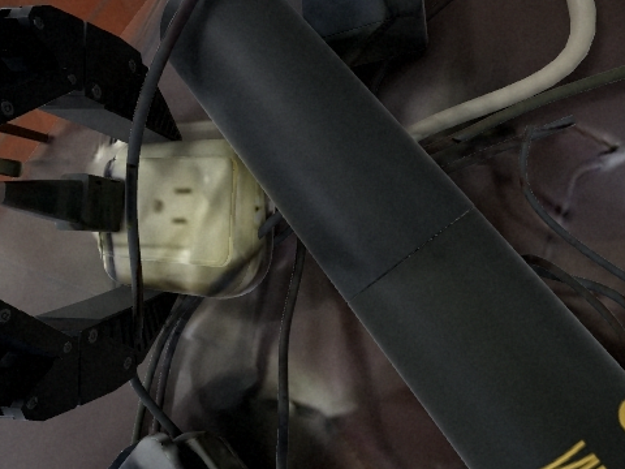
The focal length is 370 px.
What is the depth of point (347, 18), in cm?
13.9
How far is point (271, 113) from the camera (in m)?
0.110
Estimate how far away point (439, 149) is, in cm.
14.7
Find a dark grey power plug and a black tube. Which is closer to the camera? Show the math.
Dark grey power plug: pixel (85, 203), depth ~ 15.7 cm
Black tube: pixel (468, 353), depth ~ 8.9 cm
Comparison: 8.9 < 15.7
Closer to the camera: black tube
